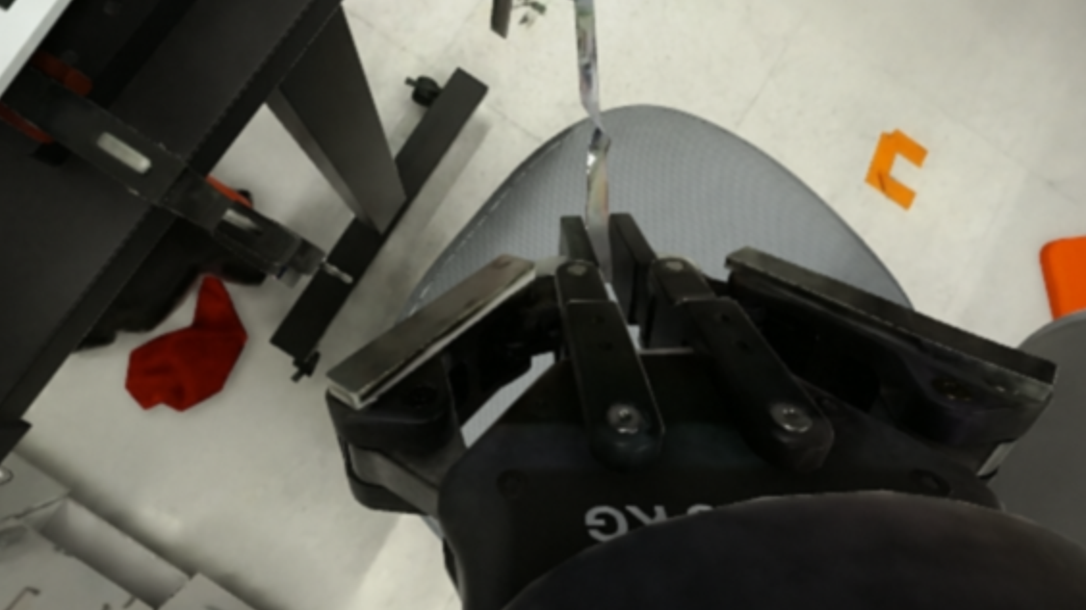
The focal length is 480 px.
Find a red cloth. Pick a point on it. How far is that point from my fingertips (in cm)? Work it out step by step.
Where the fingertips would meet: at (593, 239), depth ≈ 17.1 cm
Red cloth: at (170, 381), depth ≈ 86.8 cm
Ahead = object depth - fingertip depth = 86.8 - 17.1 = 69.7 cm
Right of the fingertips ≈ -62.5 cm
Down from the fingertips ≈ 18.5 cm
Straight-line distance = √(ahead² + right² + down²) = √(69.7² + (-62.5)² + 18.5²) = 95.4 cm
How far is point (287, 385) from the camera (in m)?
0.930
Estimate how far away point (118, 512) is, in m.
0.878
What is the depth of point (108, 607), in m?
0.662
